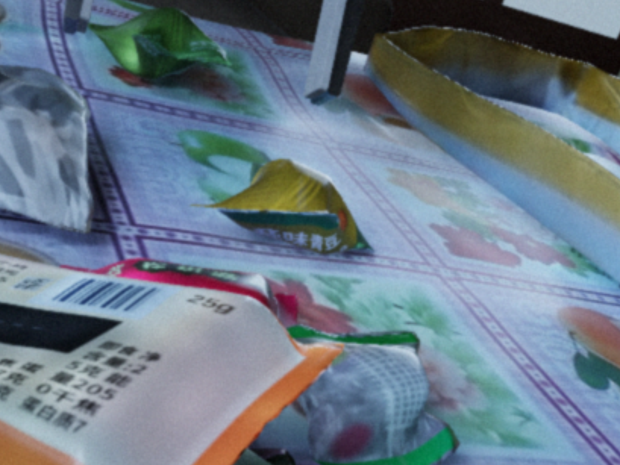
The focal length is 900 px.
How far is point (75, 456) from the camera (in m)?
0.120
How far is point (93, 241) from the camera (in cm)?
27.8
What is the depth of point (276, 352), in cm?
15.7
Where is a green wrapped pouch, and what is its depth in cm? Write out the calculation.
Position in the image: (178, 43)
Opposite edges: (152, 9), (164, 77)
Size in pixels = √((164 − 152)² + (77 − 9)²) = 69 px
Actual size ≈ 3.1 cm
Depth = focal length × actual size ÷ size in pixels = 900 × 3.1 ÷ 69 = 40.4 cm
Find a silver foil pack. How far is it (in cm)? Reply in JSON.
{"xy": [9, 144], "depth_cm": 26.5}
